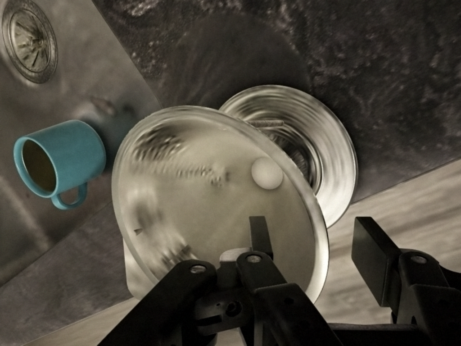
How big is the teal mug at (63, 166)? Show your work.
Actual span ≈ 11.1 cm
Opposite edges: (23, 181), (105, 152)
Span in the image = √((105 − 23)² + (181 − 152)²) = 87 px
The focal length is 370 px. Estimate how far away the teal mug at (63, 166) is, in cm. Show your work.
Depth = focal length × actual span / span in the image = 370 × 11.1 / 87 = 47.2 cm
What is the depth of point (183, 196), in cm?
20.5
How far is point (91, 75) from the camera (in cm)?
48.8
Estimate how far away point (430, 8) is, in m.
0.17
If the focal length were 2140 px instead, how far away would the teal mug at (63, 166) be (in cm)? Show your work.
Depth = focal length × actual span / span in the image = 2140 × 11.1 / 87 = 273.0 cm
